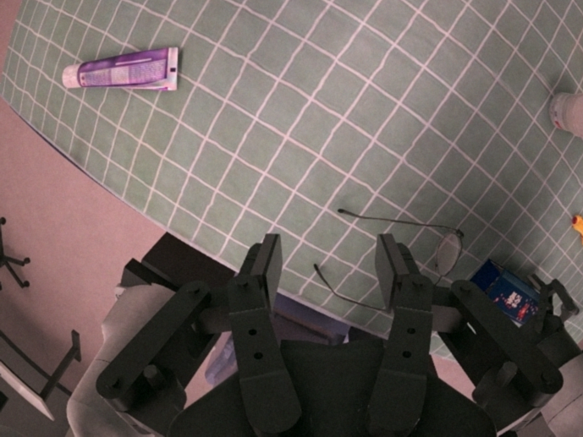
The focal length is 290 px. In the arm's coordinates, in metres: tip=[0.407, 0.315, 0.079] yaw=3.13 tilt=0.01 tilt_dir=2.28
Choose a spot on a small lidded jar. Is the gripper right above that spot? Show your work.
Small lidded jar: pixel (555, 111)
Going straight down, the gripper lands at: (326, 162)
Offset right in the image ≈ 0.283 m
Offset up in the image ≈ 0.078 m
Image right, in the arm's axes = (cos(yaw), sin(yaw)) = (cos(3.13), sin(3.13)) = (-1.000, 0.012)
Image up, in the arm's axes = (-sin(yaw), cos(yaw)) = (-0.012, -1.000)
Move = offset right × image right + offset up × image up = 0.283 × (-1.000, 0.012) + 0.078 × (-0.012, -1.000) = (-0.284, -0.075) m
Goal = tip + move = (0.407, 0.315) + (-0.284, -0.075) = (0.123, 0.240) m
Length of the move = √((-0.284)² + (-0.075)²) = 0.294 m
Lined up (within 0.02 m)? 0.294 ≥ 0.02, so no
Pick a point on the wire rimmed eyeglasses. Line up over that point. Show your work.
Wire rimmed eyeglasses: pixel (448, 247)
Going straight down, the gripper lands at: (326, 162)
Offset right in the image ≈ 0.149 m
Offset up in the image ≈ -0.099 m
Image right, in the arm's axes = (cos(yaw), sin(yaw)) = (cos(3.13), sin(3.13)) = (-1.000, 0.012)
Image up, in the arm's axes = (-sin(yaw), cos(yaw)) = (-0.012, -1.000)
Move = offset right × image right + offset up × image up = 0.149 × (-1.000, 0.012) + (-0.099) × (-0.012, -1.000) = (-0.148, 0.101) m
Goal = tip + move = (0.407, 0.315) + (-0.148, 0.101) = (0.259, 0.416) m
Length of the move = √((-0.148)² + 0.101²) = 0.179 m
Lined up already (within 0.02 m)? 0.179 ≥ 0.02, so no
